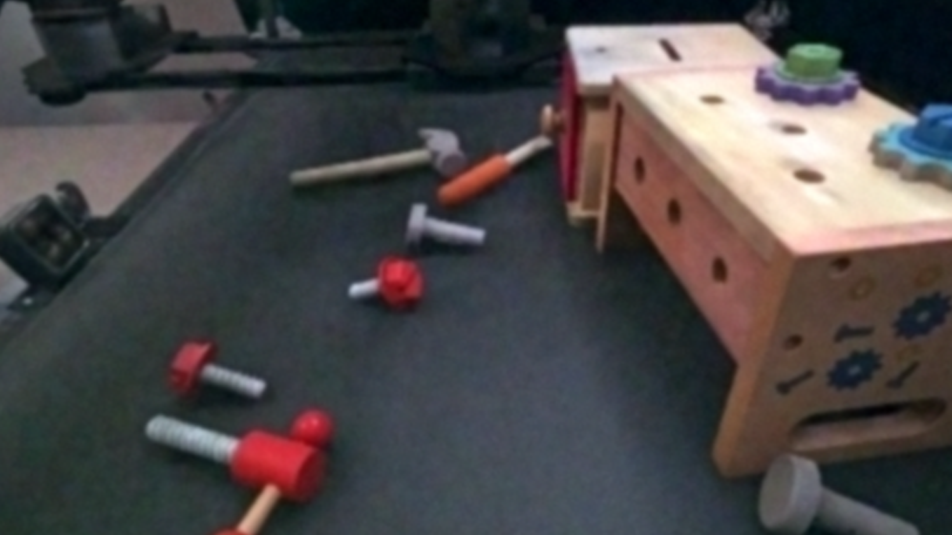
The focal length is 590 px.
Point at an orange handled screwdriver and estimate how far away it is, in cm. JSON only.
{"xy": [453, 193], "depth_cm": 48.5}
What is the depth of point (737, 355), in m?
0.26
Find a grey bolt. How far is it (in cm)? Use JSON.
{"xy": [786, 493], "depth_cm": 24.5}
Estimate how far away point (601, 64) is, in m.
0.43
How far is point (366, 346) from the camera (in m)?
0.37
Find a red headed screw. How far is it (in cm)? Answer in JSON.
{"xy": [198, 357], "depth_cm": 31.4}
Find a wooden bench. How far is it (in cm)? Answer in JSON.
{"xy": [753, 200], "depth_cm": 23.8}
